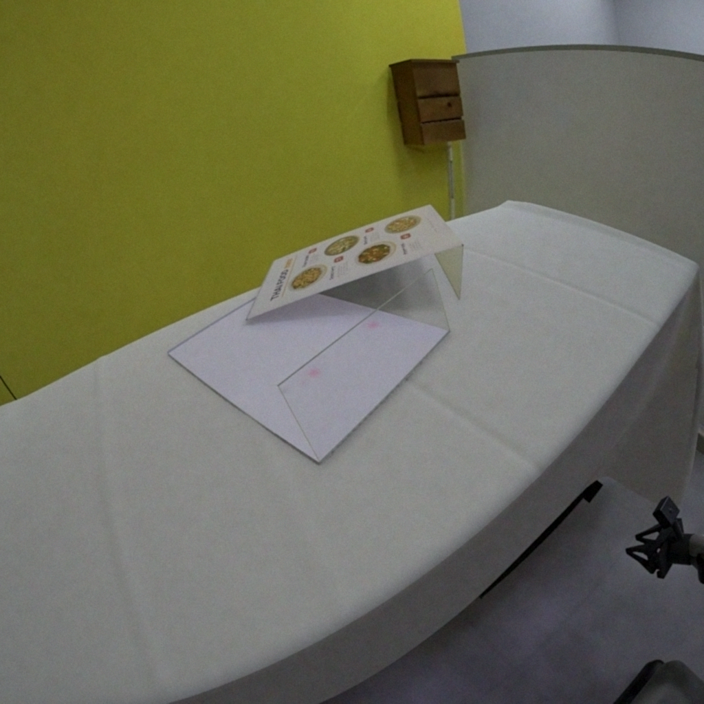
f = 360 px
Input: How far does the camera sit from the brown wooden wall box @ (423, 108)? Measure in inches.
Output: 42.8 inches
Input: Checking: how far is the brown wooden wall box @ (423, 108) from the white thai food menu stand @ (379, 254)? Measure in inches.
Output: 39.6 inches
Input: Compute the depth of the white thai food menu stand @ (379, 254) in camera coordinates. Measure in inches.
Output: 18.3 inches
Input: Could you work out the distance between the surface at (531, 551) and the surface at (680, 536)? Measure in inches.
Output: 18.7 inches
